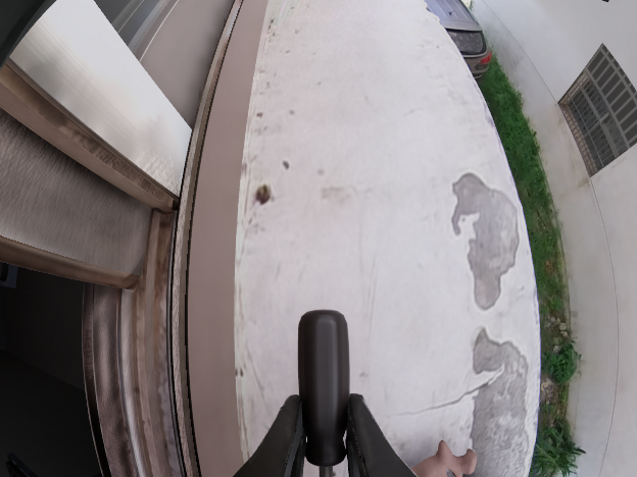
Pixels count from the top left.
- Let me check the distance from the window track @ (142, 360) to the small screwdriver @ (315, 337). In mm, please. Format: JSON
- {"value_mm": 100}
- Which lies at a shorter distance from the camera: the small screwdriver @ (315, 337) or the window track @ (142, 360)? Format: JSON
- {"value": "small screwdriver"}
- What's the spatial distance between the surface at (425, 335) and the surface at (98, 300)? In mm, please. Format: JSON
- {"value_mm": 175}
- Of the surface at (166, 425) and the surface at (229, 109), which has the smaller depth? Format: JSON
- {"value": "surface at (166, 425)"}
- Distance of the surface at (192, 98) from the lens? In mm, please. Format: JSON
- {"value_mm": 128}
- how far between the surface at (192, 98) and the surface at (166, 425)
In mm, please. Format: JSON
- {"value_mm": 177}
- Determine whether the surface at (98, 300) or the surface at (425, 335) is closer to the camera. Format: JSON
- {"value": "surface at (98, 300)"}
